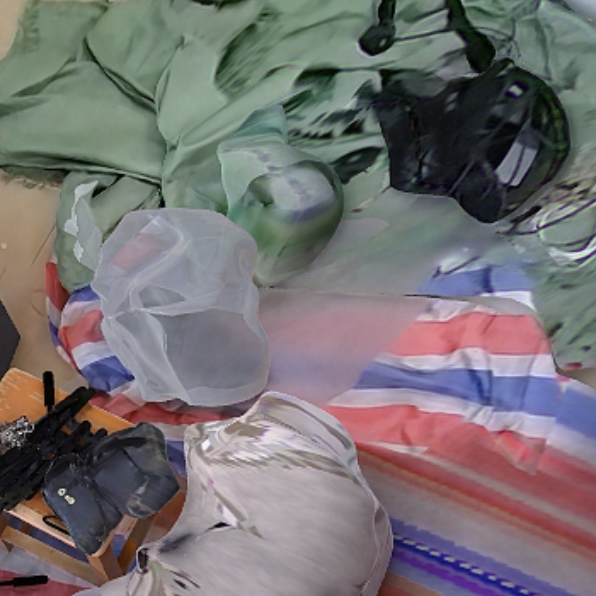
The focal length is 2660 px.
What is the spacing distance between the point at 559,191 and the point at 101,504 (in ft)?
3.77

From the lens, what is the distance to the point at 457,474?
4873 millimetres

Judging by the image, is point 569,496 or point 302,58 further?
point 302,58

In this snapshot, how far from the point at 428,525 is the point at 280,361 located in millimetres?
411

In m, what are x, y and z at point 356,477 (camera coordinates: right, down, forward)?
(0.102, 0.312, 4.629)

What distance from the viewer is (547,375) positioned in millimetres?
4893

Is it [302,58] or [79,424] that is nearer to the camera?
[79,424]

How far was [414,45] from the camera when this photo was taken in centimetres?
513.7

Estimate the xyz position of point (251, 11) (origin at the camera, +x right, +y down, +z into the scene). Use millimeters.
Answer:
(-91, -558, 5166)

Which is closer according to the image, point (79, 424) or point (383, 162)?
point (79, 424)

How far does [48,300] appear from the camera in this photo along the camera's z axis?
16.617ft

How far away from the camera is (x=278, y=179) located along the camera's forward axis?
15.882ft

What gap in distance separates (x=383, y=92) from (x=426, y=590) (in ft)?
3.20

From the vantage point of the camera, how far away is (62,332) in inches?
197.49

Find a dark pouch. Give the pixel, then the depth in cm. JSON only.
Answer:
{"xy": [97, 484], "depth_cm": 447.5}

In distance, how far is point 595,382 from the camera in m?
4.93

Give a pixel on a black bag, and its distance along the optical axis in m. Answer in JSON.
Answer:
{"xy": [491, 143], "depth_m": 5.047}

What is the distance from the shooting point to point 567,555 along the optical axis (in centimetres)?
479.9

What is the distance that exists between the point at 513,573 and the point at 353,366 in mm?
492
